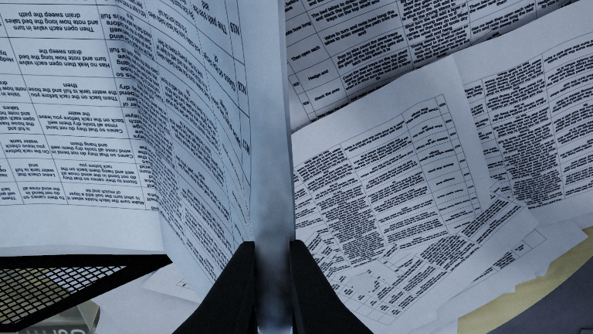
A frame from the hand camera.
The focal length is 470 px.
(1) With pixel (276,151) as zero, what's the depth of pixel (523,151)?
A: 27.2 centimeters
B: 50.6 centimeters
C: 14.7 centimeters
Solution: A
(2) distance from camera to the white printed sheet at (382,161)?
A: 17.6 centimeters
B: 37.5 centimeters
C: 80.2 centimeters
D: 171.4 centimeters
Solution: B
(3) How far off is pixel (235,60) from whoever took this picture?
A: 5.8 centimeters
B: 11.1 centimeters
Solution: B
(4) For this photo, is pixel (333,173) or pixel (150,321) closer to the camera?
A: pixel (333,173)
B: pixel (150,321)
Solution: A
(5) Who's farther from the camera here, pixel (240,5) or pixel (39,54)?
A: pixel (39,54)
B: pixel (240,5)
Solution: A
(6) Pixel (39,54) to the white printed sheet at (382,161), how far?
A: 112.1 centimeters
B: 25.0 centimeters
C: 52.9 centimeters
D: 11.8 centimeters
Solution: B
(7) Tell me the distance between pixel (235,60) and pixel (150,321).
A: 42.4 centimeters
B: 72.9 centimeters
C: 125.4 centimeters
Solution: A
